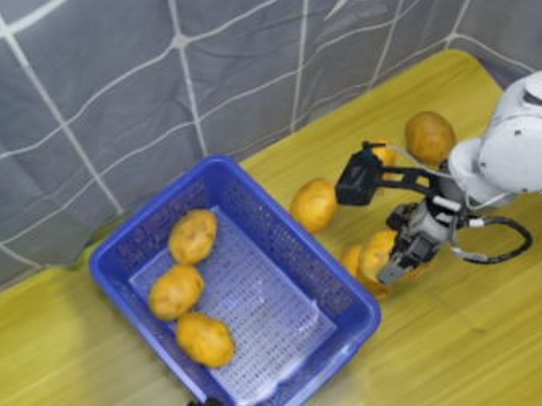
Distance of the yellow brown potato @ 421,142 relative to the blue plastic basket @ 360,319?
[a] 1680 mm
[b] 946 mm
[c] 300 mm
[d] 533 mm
c
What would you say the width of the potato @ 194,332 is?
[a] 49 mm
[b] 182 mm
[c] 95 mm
c
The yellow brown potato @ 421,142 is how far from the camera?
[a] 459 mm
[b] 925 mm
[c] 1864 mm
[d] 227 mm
b
